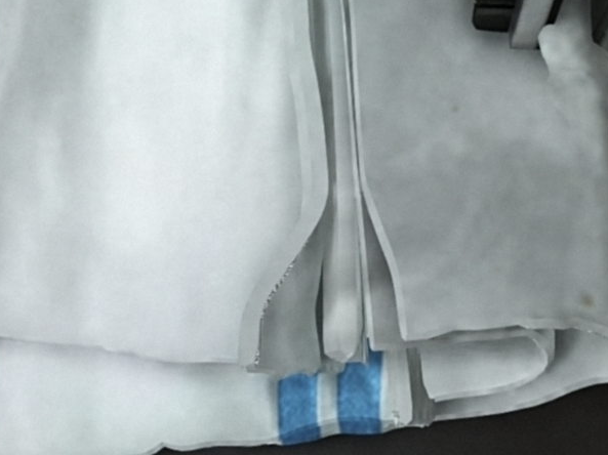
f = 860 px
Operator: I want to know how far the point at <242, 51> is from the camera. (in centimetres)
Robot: 21
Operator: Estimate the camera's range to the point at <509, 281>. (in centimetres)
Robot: 12
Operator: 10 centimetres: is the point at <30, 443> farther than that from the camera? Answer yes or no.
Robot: yes
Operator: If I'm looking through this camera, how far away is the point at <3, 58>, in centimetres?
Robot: 22
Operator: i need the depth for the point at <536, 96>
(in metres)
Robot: 0.15
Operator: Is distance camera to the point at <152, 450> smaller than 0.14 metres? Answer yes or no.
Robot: no
